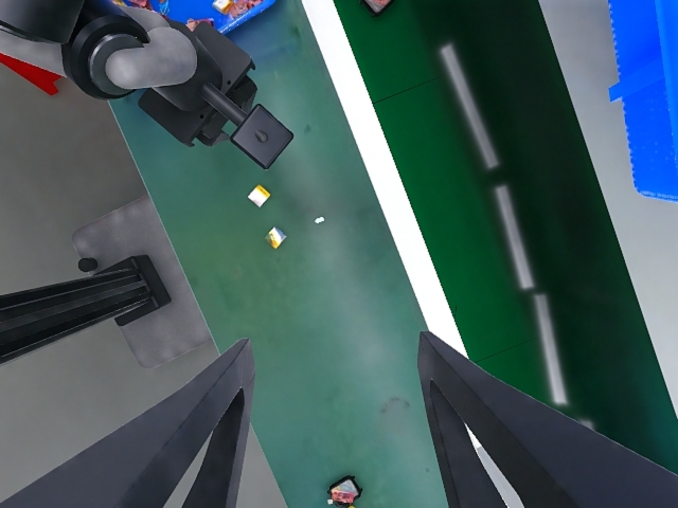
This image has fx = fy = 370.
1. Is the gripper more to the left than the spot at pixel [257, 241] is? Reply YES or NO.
NO.
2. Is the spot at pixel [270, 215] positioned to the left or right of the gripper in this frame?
left
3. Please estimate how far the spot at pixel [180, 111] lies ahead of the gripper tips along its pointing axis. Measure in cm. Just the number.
28.0
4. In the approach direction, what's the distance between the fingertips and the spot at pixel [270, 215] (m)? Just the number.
0.405
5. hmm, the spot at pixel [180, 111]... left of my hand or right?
left
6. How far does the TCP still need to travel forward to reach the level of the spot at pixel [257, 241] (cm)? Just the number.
39.0
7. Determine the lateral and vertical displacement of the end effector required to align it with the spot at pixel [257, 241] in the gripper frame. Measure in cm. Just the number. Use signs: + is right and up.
(-10.4, -14.7)
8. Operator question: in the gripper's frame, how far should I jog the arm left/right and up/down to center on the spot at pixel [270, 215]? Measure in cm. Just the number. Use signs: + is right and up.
(-8.5, -11.2)
